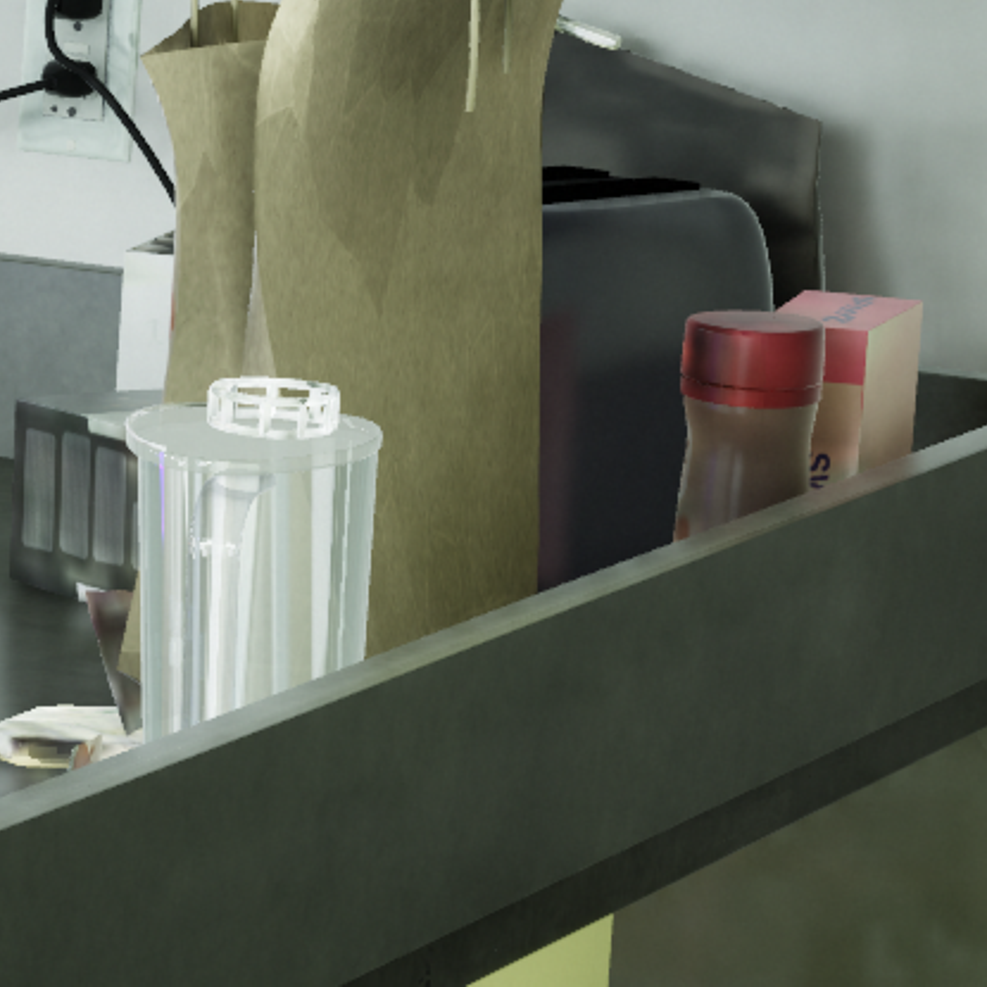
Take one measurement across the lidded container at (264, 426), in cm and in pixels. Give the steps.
Actual span ≈ 10.0 cm
Endpoints: (126, 426), (377, 426)
Apparent span = 377 - 126 = 251 px
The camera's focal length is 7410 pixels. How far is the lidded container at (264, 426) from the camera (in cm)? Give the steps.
Depth = focal length · actual span / apparent span = 7410 · 10.0 / 251 = 295.2 cm
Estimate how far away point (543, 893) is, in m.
2.914
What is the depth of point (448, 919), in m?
2.801
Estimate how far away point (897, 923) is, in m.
3.662
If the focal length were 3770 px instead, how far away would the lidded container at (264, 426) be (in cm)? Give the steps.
Depth = focal length · actual span / apparent span = 3770 · 10.0 / 251 = 150.2 cm
